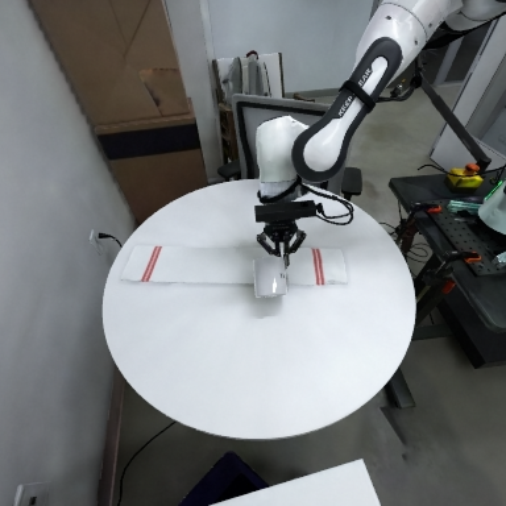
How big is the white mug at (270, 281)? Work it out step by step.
Actual span ≈ 9.6 cm
Edge pixels: (269, 257), (272, 296)
Span in the image = √((272 − 269)² + (296 − 257)²) = 39 px
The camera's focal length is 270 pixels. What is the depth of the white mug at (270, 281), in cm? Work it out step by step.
Depth = focal length × actual span ÷ span in the image = 270 × 9.6 ÷ 39 = 66.5 cm
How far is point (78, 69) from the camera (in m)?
1.26
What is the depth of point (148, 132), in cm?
150.1
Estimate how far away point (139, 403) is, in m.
1.24
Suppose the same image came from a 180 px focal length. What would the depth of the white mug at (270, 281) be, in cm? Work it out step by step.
Depth = focal length × actual span ÷ span in the image = 180 × 9.6 ÷ 39 = 44.3 cm
